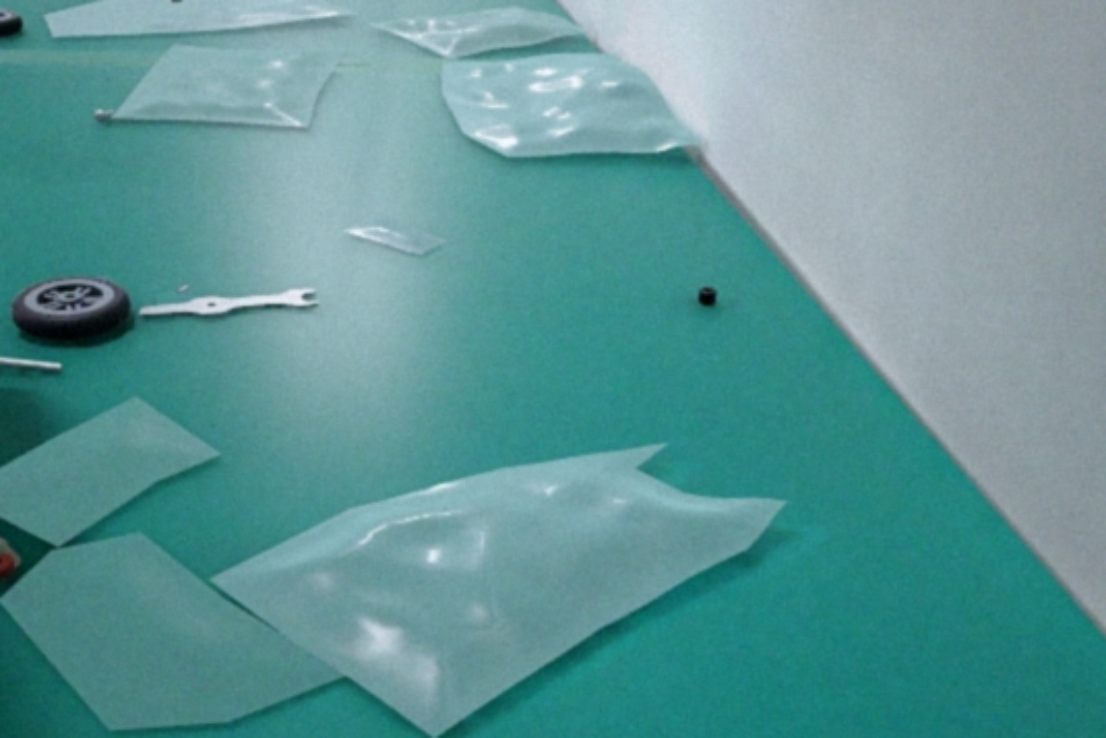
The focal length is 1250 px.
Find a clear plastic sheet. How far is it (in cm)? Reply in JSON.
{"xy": [145, 5], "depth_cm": 75.7}
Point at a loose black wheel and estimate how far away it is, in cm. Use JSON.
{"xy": [89, 313], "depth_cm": 40.1}
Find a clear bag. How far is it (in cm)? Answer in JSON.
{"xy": [497, 32], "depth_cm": 74.0}
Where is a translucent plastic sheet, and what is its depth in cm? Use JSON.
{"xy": [164, 656], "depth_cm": 28.0}
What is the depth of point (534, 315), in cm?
44.4
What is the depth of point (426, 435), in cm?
37.1
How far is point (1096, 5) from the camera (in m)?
0.298
